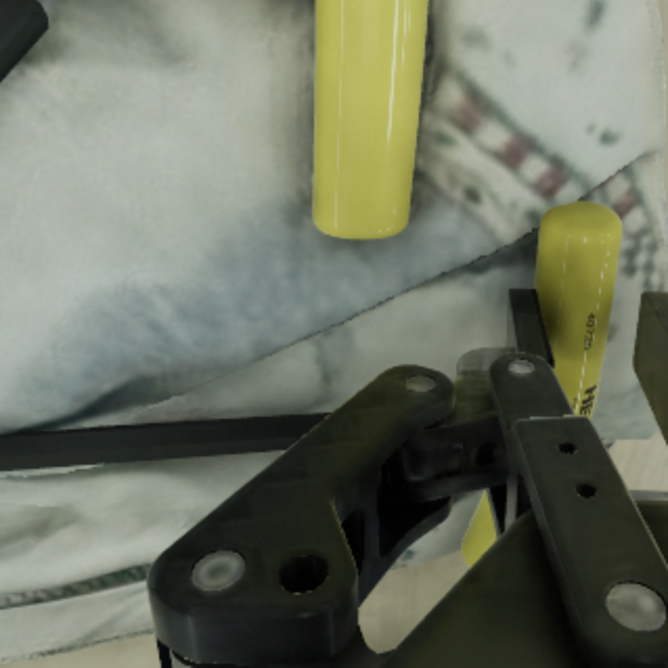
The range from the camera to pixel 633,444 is 26 cm.
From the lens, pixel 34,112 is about 15 cm away.
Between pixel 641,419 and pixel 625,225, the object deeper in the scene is pixel 641,419.
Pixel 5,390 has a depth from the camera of 17 cm.
